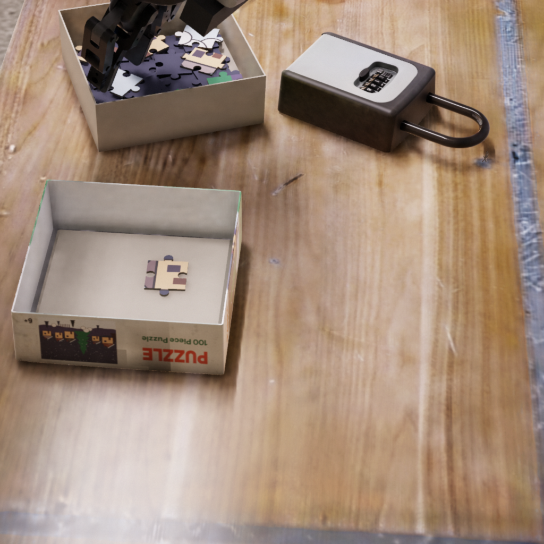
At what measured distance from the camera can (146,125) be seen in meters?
1.373

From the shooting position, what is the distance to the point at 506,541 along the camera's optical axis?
42.26 inches

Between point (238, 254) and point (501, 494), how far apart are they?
0.299m

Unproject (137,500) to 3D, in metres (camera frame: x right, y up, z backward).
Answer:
(-0.092, -0.157, -1.093)

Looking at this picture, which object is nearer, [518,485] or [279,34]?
[518,485]

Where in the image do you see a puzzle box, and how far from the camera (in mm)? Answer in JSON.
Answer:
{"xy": [98, 249], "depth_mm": 1273}

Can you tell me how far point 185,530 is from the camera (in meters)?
1.075

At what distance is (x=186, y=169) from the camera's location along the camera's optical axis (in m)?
1.362

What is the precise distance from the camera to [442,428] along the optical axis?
1.147 m

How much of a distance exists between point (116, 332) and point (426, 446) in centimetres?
23.8

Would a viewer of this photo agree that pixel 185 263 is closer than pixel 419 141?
Yes

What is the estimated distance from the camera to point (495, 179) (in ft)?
4.459

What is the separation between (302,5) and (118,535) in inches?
26.12

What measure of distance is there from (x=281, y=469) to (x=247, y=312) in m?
0.160

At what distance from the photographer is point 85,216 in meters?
1.289

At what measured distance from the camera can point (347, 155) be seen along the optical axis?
1.380m

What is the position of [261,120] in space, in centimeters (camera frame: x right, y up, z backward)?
(-1.0, 13.3, -140.9)

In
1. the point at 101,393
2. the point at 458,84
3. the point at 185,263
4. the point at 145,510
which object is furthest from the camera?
the point at 458,84
